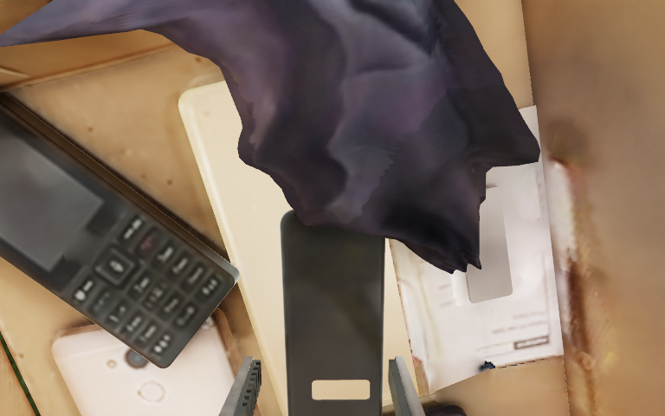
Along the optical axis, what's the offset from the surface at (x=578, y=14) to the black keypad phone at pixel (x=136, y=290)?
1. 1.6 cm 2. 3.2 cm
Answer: 2.
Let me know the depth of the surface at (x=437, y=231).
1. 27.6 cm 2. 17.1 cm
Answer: 2.
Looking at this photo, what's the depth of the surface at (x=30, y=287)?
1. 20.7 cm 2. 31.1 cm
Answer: 1.
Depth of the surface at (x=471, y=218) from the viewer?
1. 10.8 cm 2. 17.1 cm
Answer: 2.
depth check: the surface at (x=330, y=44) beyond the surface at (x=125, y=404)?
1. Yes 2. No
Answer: 2.
